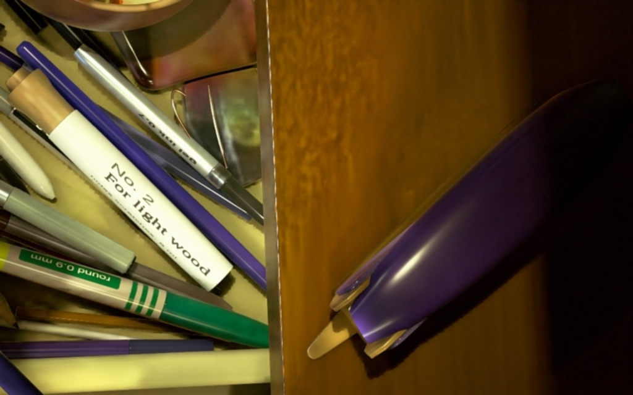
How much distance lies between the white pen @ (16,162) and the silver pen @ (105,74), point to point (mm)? 51 mm
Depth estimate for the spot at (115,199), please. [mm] 534 mm
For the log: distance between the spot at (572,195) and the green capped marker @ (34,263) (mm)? 213 mm
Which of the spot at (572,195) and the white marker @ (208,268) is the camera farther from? the white marker @ (208,268)
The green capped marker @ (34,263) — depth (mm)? 515 mm
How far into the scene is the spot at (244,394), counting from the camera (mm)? 544 mm
